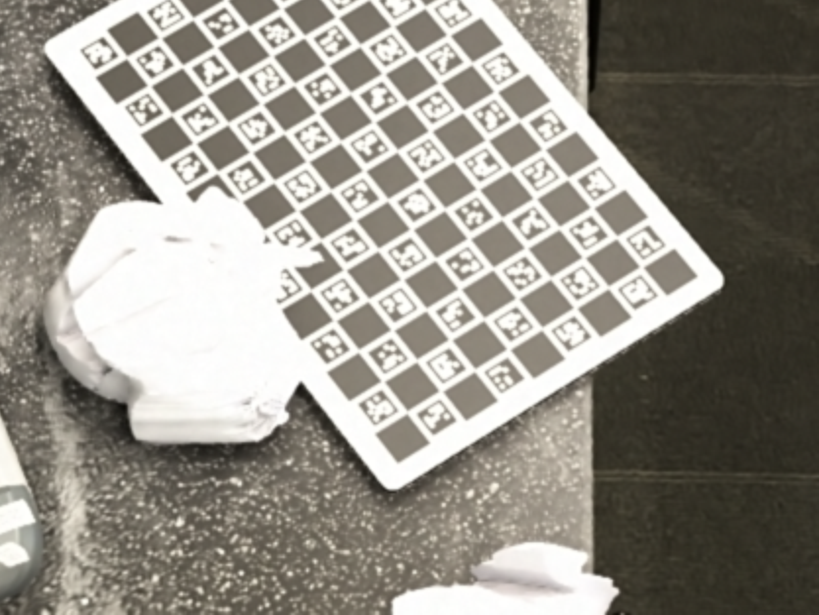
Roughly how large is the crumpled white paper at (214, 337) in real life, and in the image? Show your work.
True size ≈ 12.4 cm
Edges: (76, 249), (294, 389)
Size in the image = √((294 − 76)² + (389 − 249)²) = 259 px
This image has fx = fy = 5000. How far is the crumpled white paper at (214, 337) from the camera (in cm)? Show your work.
Distance from the camera = focal length × true size ÷ size in the image = 5000 × 12.4 ÷ 259 = 239.4 cm
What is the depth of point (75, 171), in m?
2.481
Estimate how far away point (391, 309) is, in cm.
242.0
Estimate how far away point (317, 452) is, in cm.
239.3
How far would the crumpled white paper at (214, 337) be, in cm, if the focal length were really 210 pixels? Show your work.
Distance from the camera = focal length × true size ÷ size in the image = 210 × 12.4 ÷ 259 = 10.1 cm
